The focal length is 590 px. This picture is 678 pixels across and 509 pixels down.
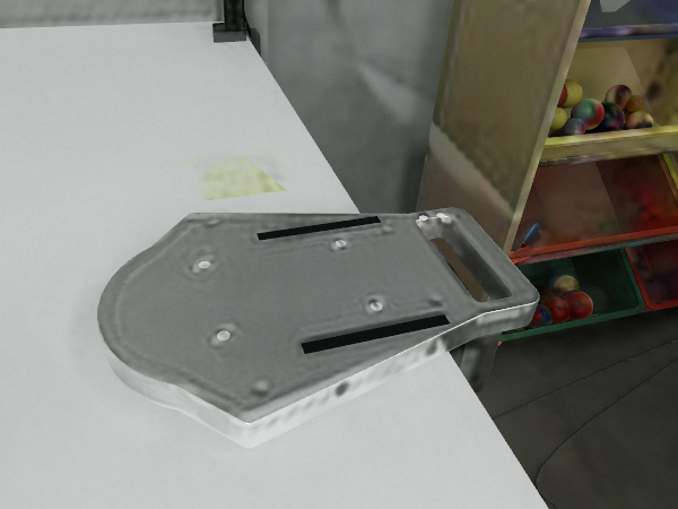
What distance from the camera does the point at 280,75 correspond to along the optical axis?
1.074 meters

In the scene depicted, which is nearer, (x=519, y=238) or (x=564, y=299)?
(x=519, y=238)

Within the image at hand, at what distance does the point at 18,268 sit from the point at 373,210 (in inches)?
38.84

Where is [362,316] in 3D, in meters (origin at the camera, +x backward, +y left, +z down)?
(-0.370, -0.014, 0.039)

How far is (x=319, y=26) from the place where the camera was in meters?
1.043

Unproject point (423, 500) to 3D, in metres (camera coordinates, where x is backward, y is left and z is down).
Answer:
(-0.300, -0.043, 0.125)

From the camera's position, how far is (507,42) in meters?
0.827

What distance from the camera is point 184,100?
2.130ft

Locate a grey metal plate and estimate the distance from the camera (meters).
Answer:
[214,308], 0.366 meters

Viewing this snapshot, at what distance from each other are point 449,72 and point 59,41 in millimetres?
593

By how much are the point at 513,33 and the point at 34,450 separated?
0.760 meters

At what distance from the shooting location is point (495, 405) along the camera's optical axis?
128.0cm

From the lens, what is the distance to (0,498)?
0.284 m

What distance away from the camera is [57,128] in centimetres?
57.9

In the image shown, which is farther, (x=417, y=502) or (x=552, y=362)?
(x=552, y=362)

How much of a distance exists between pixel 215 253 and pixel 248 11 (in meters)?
0.591

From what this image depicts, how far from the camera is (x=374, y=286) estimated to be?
0.393 m

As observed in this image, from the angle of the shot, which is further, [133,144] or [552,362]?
[552,362]
